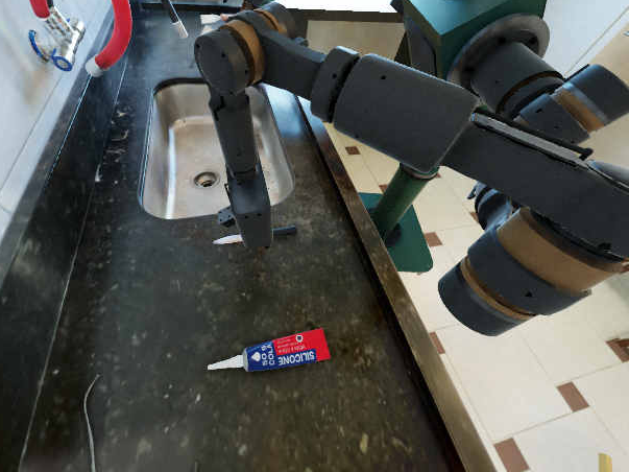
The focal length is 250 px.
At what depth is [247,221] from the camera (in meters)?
0.300

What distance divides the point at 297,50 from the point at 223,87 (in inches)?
2.85

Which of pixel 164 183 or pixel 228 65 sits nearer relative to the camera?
pixel 228 65

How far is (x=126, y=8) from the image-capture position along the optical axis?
0.952 ft

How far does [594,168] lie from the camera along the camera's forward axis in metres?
0.171

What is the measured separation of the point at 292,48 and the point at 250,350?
0.355m

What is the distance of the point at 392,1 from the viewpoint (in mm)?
884

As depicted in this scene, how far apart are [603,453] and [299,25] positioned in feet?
7.695

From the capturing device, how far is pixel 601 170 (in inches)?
6.72

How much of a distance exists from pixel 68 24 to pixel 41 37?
0.050m

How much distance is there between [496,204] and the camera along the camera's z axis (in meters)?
0.296

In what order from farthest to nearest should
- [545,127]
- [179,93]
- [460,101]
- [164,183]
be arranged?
[179,93] → [164,183] → [545,127] → [460,101]

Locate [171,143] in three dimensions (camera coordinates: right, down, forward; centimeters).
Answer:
(-48.7, -31.1, 77.4)

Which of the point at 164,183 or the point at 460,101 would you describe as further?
the point at 164,183

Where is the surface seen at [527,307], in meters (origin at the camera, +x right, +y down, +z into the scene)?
(0.154, 0.052, 0.205)

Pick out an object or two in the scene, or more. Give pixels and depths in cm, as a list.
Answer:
- chrome wall tap (61,29): 35.6 cm
- red tap spout (95,66): 36.2 cm

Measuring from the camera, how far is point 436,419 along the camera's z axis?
364 millimetres

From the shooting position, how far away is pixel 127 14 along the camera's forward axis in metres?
0.295
